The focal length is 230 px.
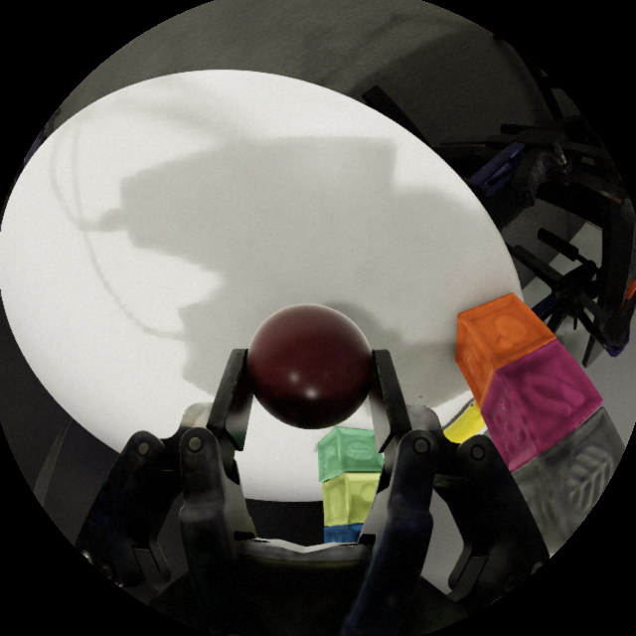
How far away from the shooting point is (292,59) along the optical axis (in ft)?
1.35

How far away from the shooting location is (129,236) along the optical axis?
0.327 ft

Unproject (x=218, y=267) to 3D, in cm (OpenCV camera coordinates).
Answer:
(-5.5, -2.8, 11.8)

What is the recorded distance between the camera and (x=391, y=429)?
62 mm

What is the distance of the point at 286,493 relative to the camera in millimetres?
514

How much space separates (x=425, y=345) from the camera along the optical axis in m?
0.16

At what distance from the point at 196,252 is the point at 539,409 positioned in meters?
0.20

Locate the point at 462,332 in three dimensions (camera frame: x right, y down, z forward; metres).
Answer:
(0.104, 0.010, 0.143)

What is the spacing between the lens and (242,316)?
13.9cm

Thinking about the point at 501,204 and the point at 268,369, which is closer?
the point at 268,369

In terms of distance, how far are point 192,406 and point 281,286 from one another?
3.13 inches

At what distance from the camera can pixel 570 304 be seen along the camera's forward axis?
0.604 ft

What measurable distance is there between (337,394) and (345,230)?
77 millimetres

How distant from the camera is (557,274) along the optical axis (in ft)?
0.66

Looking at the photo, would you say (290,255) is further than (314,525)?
No

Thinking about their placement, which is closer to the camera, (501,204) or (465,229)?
(465,229)

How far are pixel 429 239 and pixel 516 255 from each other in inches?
14.72
